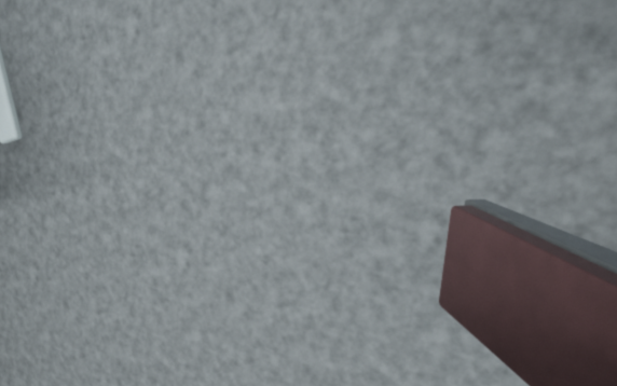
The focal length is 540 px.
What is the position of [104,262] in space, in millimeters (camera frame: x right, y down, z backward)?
(-532, 179, -1290)

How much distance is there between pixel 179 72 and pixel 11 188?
65.0 cm

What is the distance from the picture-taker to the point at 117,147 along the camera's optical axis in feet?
4.008

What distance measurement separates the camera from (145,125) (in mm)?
1186

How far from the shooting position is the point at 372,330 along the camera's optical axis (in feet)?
3.538

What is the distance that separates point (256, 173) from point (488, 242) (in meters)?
1.030

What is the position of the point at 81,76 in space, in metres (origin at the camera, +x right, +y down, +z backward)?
(-0.555, -0.285, -1.227)

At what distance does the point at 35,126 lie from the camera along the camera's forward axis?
130.3cm

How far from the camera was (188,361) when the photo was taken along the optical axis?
1.244 meters

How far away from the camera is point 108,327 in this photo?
131.9cm

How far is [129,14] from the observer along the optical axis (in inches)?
45.52

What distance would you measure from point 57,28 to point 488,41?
3.065ft

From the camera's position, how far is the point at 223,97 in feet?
3.644

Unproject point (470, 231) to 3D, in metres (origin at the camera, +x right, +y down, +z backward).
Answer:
(0.025, 0.007, -0.097)

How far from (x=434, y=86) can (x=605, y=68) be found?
22.4 centimetres

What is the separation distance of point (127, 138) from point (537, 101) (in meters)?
0.804

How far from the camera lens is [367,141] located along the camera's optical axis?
1030 millimetres
